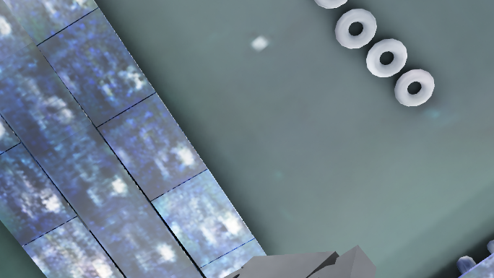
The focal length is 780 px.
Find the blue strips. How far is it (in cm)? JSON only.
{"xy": [133, 218], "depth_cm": 32.5}
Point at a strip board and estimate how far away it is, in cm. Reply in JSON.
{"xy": [180, 205], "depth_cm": 32.4}
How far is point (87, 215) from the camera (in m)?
0.323
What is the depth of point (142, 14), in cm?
30.2
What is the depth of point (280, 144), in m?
0.331
